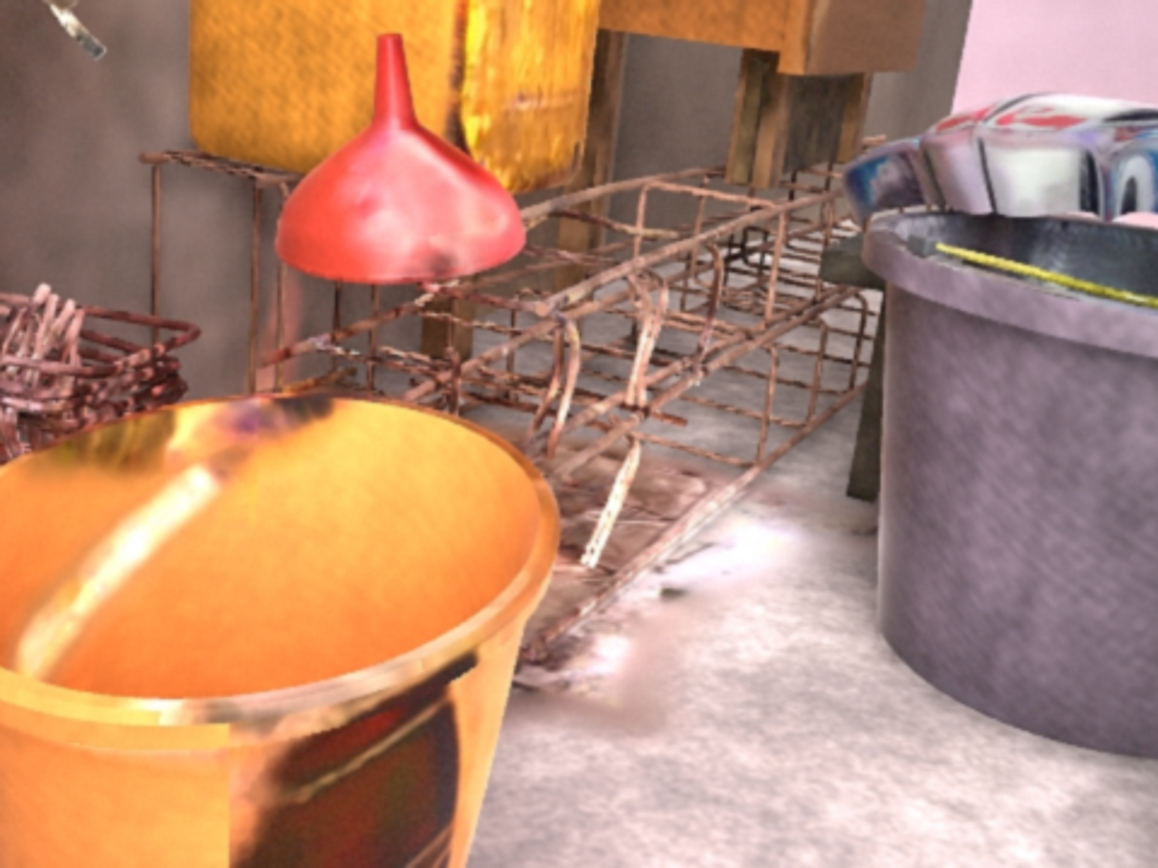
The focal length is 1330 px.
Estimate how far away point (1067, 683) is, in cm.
72.4
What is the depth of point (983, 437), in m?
0.71
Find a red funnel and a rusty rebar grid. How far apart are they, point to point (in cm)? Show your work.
Red funnel: at (394, 201), depth: about 74.9 cm
Rusty rebar grid: at (635, 384), depth: about 83.7 cm
Gap in the image plane: about 17.2 cm
Depth gap = 83.7 - 74.9 = 8.8 cm
Straight-line distance = sqrt(gap in the image plane^2 + depth gap^2) = sqrt(17.2^2 + 8.8^2) = 19.3 cm
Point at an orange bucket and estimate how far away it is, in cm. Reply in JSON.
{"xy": [68, 613], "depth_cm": 52.9}
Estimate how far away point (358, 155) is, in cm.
76.8
